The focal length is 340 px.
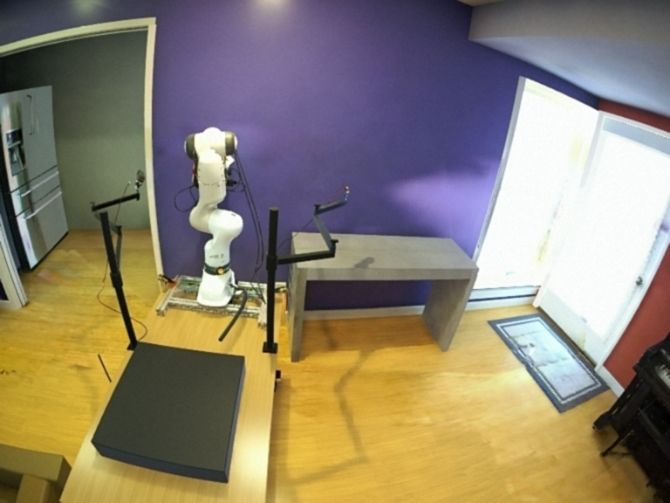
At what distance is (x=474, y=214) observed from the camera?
8.113ft

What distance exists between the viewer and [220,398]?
3.138 feet

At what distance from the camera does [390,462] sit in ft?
5.212

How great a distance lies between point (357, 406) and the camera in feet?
6.319

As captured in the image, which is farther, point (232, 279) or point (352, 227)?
point (352, 227)

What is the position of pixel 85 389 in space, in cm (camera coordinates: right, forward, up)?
(-157.9, 161.4, -87.6)

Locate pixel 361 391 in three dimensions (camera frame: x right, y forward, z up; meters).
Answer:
(0.170, 2.036, -0.895)

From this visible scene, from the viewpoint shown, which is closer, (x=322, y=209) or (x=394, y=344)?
(x=322, y=209)

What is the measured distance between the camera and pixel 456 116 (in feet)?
6.753

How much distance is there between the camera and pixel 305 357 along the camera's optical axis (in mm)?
2250

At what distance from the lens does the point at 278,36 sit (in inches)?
63.58

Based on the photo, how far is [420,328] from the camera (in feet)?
8.752

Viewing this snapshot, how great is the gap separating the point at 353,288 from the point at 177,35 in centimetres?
210.6

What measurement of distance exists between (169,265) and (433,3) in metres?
2.447

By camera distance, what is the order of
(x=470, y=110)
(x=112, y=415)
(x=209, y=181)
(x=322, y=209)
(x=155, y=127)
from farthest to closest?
(x=470, y=110)
(x=155, y=127)
(x=322, y=209)
(x=209, y=181)
(x=112, y=415)

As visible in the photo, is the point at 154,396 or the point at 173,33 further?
the point at 173,33

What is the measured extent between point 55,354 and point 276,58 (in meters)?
2.474

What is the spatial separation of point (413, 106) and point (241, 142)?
3.591 feet

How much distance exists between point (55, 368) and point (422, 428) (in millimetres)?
2468

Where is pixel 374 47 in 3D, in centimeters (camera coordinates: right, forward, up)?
(23.5, 174.7, 120.6)

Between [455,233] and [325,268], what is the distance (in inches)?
47.57

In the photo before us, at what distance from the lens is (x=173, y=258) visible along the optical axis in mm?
2133

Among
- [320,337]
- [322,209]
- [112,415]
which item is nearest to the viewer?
[112,415]
